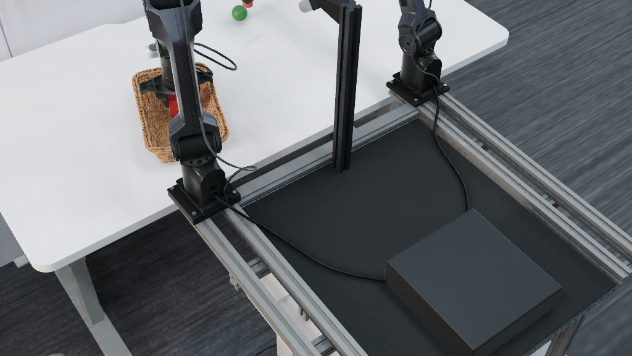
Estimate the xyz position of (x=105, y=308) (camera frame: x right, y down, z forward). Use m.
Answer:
(-0.656, 0.408, 2.329)

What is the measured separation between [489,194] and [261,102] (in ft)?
2.010

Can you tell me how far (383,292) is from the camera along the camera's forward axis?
1.453 meters

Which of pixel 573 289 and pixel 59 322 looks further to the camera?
pixel 59 322

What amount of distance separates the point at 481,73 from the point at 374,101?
1412mm

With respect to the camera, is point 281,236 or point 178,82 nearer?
point 178,82

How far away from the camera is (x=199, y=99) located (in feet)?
4.571

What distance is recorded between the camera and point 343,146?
1.609 meters

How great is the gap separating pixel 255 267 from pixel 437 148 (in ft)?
1.728

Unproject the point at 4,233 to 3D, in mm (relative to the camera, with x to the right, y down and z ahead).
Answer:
(-978, 175, 2342)

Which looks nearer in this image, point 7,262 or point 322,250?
point 322,250

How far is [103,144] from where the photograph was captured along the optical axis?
176.1 cm

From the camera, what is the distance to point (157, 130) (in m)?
1.798

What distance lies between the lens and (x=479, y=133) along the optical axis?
174.5 centimetres

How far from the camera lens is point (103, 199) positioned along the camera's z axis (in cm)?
164.4

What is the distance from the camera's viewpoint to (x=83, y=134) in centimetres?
178.3

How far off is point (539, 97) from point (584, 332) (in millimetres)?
1107
